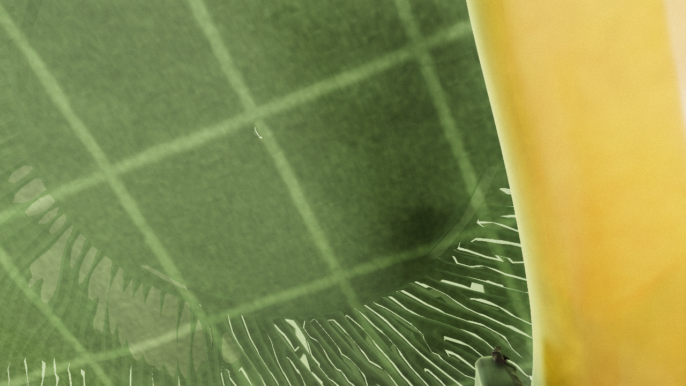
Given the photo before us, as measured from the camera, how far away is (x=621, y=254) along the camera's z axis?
0.074 m

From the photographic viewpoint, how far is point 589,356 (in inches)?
3.32

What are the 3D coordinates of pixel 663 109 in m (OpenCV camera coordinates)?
(0.032, -0.008, 0.065)

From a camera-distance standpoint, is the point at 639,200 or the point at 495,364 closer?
the point at 639,200

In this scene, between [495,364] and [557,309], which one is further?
[495,364]

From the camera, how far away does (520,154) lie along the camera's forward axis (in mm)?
76

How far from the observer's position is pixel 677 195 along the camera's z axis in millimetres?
69

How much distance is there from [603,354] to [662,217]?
21mm

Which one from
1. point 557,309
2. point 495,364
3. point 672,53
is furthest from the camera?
point 495,364

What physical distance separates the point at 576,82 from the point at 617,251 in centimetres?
2.1

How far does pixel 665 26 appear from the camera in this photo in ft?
0.202

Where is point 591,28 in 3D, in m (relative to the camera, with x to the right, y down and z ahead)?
(0.024, -0.016, 0.062)

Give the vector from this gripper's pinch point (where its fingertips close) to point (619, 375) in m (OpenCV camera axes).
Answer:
(-0.011, -0.014, -0.034)

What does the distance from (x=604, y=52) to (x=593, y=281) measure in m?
0.028

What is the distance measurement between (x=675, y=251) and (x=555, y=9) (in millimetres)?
31

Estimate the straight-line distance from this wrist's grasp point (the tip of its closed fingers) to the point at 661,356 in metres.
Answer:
0.041

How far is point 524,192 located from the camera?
0.079m

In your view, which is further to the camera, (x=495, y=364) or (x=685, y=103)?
(x=495, y=364)

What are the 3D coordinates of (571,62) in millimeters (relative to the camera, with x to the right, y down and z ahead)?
(22, -13, 65)

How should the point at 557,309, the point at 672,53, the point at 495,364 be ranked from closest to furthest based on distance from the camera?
the point at 672,53 → the point at 557,309 → the point at 495,364

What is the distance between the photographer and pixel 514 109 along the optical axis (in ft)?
0.237

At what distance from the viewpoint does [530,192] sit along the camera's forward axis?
0.078 metres

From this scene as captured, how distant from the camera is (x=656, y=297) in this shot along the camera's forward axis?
2.99 inches
